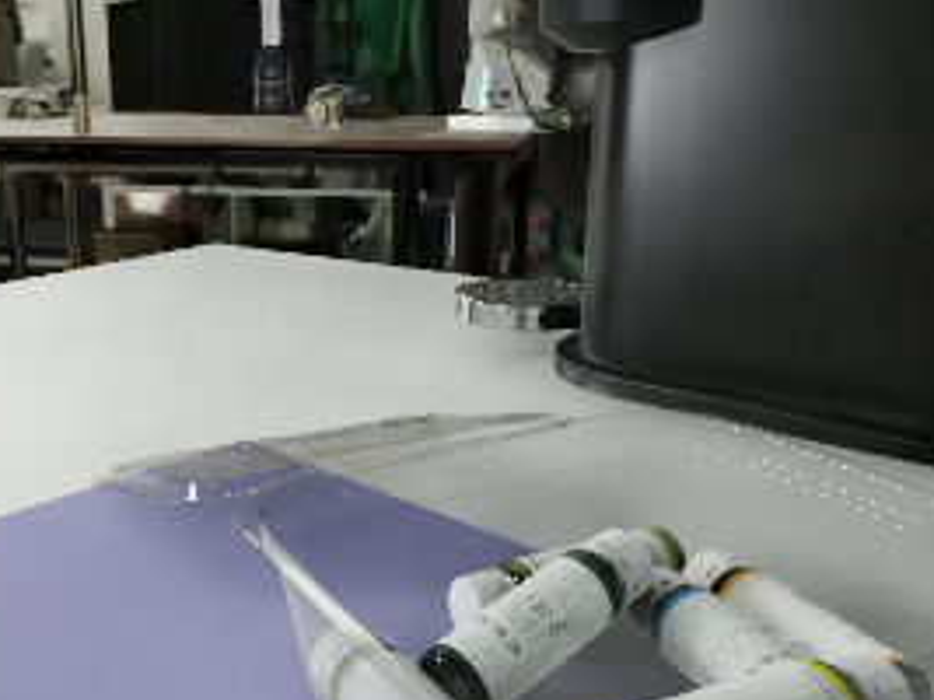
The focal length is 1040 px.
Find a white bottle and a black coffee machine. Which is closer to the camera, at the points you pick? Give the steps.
White bottle: at (487, 666), depth ≈ 27.3 cm
Black coffee machine: at (918, 8), depth ≈ 45.5 cm
Compare the depths: 27.3 < 45.5
Answer: white bottle
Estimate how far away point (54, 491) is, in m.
0.456
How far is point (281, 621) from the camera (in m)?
0.343
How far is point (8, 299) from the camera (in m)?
0.841
